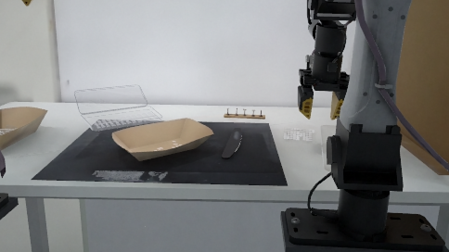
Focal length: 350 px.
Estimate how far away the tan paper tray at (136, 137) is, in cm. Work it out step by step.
Actual span ~ 18.6 cm
Opposite edges: (121, 147), (209, 127)
Apparent span = sqrt((209 - 121)**2 + (147 - 127)**2) = 90 px
Depth = focal length * actual span / apparent span = 350 * 18.6 / 90 = 72.3 cm
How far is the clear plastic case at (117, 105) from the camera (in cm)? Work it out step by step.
Actual span ~ 19.1 cm
Opposite edges: (78, 111), (148, 102)
Apparent span = sqrt((148 - 78)**2 + (111 - 102)**2) = 71 px
Depth = focal length * actual span / apparent span = 350 * 19.1 / 71 = 94.2 cm
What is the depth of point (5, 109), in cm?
87.5
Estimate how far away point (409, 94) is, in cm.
87.0
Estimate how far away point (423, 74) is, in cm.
81.7
